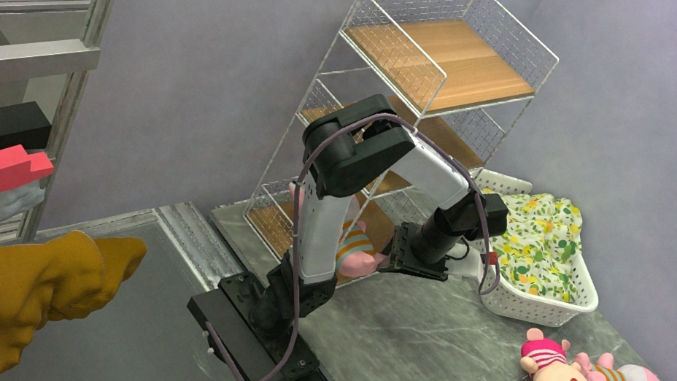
Euclidean the white plastic basket at (553,316)–the wire shelf at (395,91): 0.65 m
the wire shelf at (395,91) compared to the white plastic basket at (553,316), nearer: the wire shelf
the spot at pixel (291,99) or the spot at pixel (71,256) farther away: the spot at pixel (291,99)
the mustard brown garment at (8,312) camera depth: 1.17 m
range the spot at pixel (329,38) to the mustard brown garment at (8,312): 0.67 m
